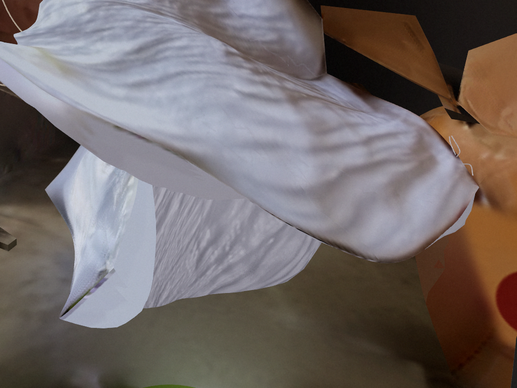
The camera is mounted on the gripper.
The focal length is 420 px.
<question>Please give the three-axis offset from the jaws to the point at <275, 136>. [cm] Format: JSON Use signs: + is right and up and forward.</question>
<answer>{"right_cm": 1.3, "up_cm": 3.4, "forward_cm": 20.9}</answer>
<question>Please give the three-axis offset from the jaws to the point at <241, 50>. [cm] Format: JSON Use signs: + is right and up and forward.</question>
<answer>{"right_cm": -1.3, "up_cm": 10.6, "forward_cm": 31.9}</answer>
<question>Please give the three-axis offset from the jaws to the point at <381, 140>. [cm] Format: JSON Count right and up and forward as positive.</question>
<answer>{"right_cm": 9.8, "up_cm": 3.0, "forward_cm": 25.8}</answer>
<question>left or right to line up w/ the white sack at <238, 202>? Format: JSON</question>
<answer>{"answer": "left"}</answer>
